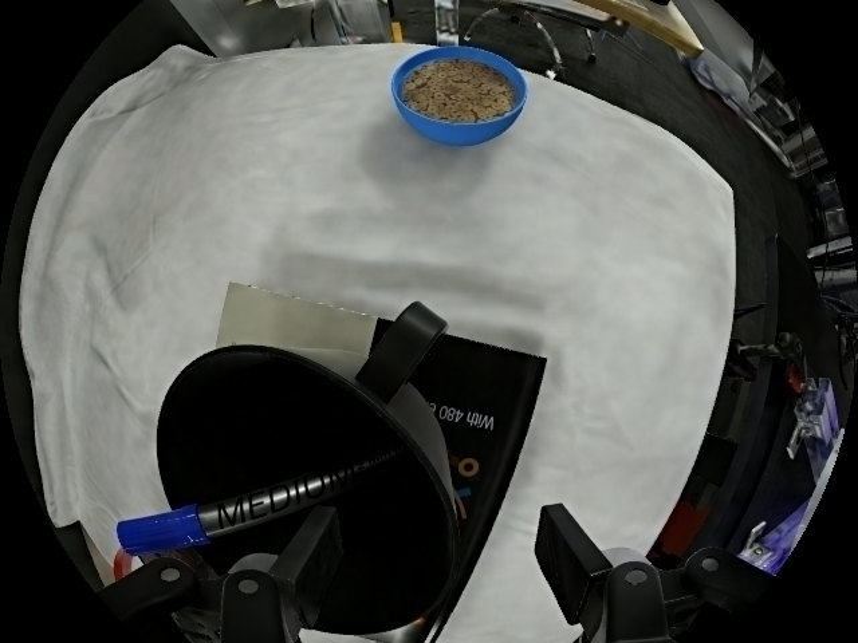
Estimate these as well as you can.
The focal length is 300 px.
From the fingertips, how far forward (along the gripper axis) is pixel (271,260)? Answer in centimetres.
~11.1 centimetres.

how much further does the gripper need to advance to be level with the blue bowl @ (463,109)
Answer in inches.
~2.8 inches.

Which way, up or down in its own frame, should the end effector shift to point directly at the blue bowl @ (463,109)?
Up.

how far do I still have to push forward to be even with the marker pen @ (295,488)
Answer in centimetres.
~1.8 centimetres.

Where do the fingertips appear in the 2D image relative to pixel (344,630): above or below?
Above.

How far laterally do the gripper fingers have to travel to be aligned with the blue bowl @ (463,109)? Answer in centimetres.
2.1 centimetres right.

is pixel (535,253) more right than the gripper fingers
Yes.

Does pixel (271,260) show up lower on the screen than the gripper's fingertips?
No.

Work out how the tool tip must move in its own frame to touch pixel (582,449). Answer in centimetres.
10.7 centimetres right, then 1.5 centimetres down, then 9.7 centimetres forward.

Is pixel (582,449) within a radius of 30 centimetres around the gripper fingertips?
Yes.

